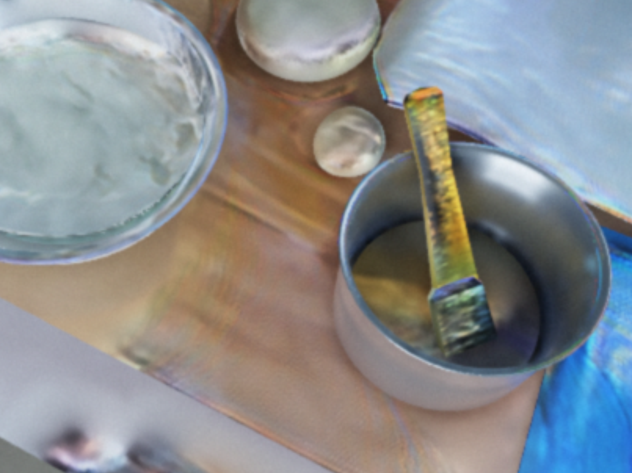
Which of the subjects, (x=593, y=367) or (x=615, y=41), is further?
(x=615, y=41)

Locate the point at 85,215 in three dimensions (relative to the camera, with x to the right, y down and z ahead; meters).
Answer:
(-0.132, -0.012, 0.454)

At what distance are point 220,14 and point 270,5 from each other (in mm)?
50

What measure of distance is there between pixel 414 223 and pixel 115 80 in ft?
0.700

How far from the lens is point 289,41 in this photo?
545mm

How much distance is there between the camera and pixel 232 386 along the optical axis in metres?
0.457

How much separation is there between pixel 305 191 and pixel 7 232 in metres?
0.188

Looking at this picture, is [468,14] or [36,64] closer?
[36,64]

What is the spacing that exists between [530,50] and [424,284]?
180mm

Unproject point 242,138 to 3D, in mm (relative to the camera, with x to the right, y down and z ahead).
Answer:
(-49, -66, 538)

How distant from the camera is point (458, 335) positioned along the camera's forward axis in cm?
46.0

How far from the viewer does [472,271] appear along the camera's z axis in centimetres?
45.9

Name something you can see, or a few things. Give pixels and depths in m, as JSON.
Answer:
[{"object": "small dough ball", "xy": [341, 144], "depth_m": 0.521}, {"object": "yellow brush", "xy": [447, 232], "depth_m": 0.450}]

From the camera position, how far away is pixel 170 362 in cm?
46.0

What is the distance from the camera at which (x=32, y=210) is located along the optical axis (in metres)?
0.451

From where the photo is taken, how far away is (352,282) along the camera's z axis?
1.330ft

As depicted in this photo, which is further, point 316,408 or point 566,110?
point 566,110

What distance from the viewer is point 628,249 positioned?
20.55 inches
